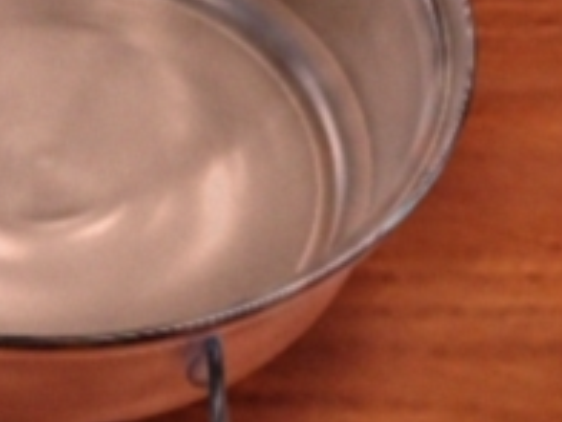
How far off is the surface at column 365, row 99 from the surface at column 47, row 245? Roughly is fine. Approximately 2 in.
Would you say the surface at column 242, row 124 sits under 11 in away from the camera? yes
Depth check: which is nearer the camera, the surface at column 325, row 331 or the surface at column 193, row 4? The closer one is the surface at column 325, row 331.
Depth of the surface at column 182, row 136 from the viewer? Roughly is fine. Close to 7 in.
If I'm looking through this camera, how far away is the surface at column 47, row 245? Roughly is fine. I'd estimate 6 in.
